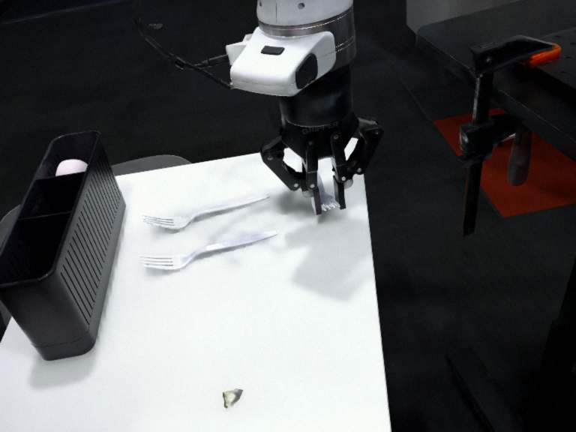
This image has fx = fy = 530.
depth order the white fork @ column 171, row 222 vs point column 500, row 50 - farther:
white fork @ column 171, row 222
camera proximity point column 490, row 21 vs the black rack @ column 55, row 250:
black rack @ column 55, row 250
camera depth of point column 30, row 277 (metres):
0.535
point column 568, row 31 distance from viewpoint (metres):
0.599
